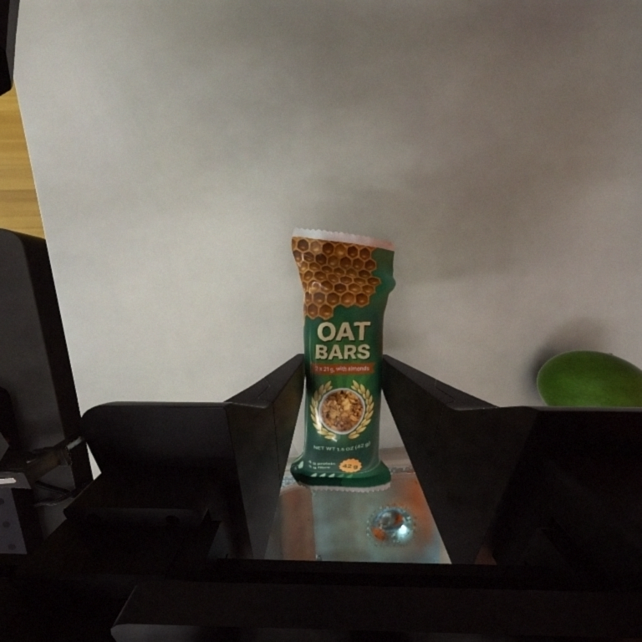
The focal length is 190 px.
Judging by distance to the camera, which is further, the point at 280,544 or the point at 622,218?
the point at 280,544

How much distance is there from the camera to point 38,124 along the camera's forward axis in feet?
0.500

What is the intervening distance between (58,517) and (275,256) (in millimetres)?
363

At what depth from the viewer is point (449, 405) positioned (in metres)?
0.057

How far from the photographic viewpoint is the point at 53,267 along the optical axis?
0.537 feet

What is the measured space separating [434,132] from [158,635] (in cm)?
26.4

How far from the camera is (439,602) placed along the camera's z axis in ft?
0.074

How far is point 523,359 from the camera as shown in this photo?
0.186 meters

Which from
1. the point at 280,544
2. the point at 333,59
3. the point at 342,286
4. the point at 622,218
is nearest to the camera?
the point at 342,286

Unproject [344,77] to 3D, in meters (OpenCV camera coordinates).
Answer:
(0.019, -0.196, 0.156)

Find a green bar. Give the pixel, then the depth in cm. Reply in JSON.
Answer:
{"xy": [342, 334], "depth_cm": 9.2}

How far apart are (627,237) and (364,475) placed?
0.310 meters

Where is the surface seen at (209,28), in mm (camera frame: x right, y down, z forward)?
(-86, -225, 150)

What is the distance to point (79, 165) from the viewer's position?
15.6 centimetres

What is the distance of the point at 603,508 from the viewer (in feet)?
0.095

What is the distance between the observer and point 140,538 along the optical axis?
1.31 inches

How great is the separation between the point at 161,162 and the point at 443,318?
274mm

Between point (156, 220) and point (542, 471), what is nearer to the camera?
point (542, 471)
